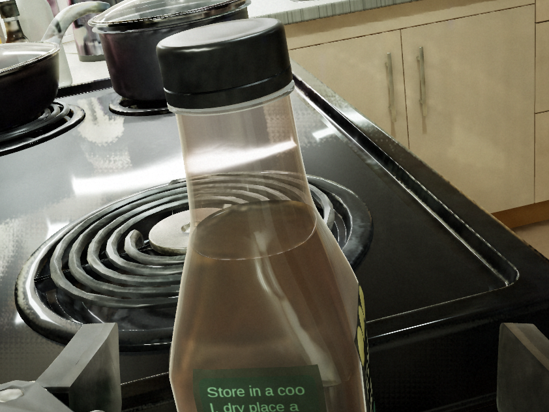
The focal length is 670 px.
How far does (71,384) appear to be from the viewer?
11.8 centimetres

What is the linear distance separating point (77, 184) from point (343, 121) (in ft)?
0.811

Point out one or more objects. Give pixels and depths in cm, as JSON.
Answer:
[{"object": "frying pan", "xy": [6, 94], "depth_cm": 73.1}]

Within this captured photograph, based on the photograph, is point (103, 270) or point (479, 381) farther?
point (103, 270)

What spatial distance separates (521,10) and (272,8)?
0.726 metres

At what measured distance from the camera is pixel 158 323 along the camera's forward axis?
420 millimetres

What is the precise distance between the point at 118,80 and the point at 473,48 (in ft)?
4.640

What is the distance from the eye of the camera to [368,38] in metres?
1.868

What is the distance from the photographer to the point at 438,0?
6.125ft

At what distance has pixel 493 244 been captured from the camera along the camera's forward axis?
0.366m

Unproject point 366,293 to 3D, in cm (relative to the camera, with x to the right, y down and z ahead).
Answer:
(5.0, 4.7, 36.2)

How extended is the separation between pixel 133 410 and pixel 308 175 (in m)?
0.269

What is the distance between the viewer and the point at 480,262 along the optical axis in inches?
14.57

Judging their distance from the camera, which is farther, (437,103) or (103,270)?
(437,103)

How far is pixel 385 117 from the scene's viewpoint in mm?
1967

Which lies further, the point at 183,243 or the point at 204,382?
the point at 183,243

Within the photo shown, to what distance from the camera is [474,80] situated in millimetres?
1978

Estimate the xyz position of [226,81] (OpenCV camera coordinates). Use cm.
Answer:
(-1.3, -3.4, 18.4)
